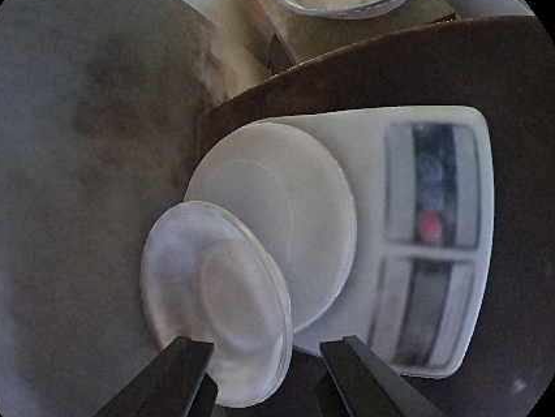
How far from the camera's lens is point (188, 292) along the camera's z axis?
157mm

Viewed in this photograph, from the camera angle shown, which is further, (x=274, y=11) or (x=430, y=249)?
(x=274, y=11)

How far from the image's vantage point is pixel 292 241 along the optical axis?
123 mm

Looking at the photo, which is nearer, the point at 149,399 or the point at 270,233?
the point at 149,399

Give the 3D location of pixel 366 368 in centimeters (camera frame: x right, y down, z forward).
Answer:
(2.2, 3.8, 4.3)

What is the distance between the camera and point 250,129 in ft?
0.478

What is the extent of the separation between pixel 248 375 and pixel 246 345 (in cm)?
2.3

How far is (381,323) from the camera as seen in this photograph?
0.106 m

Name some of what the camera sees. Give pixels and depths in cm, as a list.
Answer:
- small white container [205, 269]: 15.3 cm

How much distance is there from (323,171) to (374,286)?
6.6cm

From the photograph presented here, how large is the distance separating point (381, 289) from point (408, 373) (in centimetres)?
5.8

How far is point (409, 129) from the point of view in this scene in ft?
0.350

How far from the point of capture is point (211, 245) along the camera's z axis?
0.496 feet

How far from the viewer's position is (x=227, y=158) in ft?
0.507

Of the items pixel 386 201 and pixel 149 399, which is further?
pixel 386 201

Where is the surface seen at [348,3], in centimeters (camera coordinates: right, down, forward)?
(7.9, -21.6, 16.7)

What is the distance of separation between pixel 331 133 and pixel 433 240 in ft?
0.270

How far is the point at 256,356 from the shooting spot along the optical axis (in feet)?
0.408
